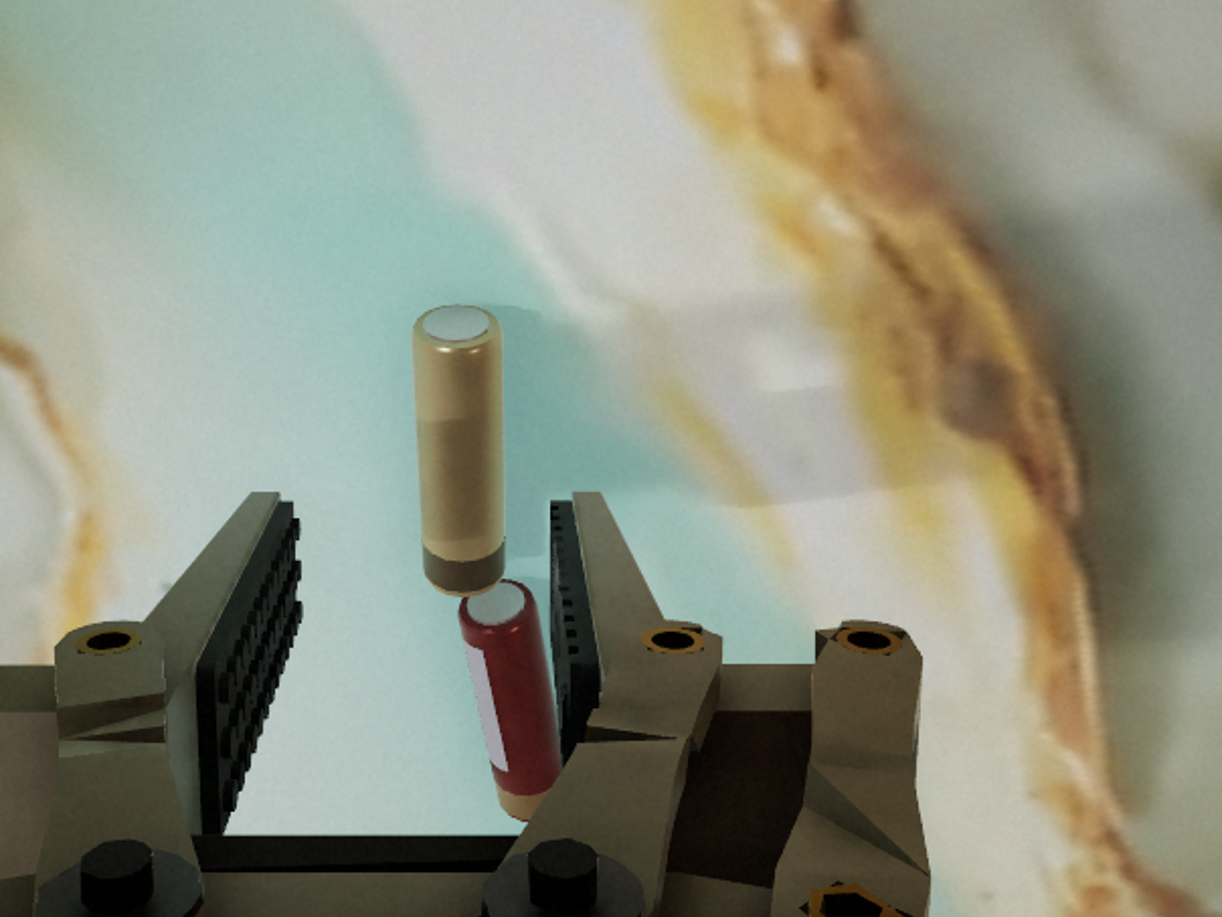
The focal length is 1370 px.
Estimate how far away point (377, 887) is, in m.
0.098
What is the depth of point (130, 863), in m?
0.086
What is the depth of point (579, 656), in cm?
13.9
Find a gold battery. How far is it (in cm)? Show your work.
Position in the image: (468, 355)
Edge pixels: (417, 451), (503, 449)
Apparent size = √((503 - 417)² + (451 - 449)²) = 86 px
True size ≈ 1.3 cm
Depth = focal length · true size / apparent size = 1370 · 1.3 / 86 = 20.7 cm
